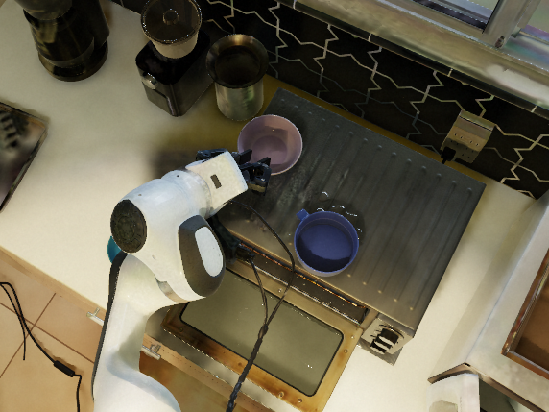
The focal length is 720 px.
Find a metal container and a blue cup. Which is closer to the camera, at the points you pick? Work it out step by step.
Metal container: at (246, 61), depth ~ 158.8 cm
Blue cup: at (332, 252), depth ~ 122.8 cm
Comparison: 122.8 < 158.8
Closer to the camera: blue cup
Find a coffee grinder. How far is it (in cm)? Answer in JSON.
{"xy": [174, 29], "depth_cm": 144.1}
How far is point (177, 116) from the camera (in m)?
1.651
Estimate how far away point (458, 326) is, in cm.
138.5
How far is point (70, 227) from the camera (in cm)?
158.3
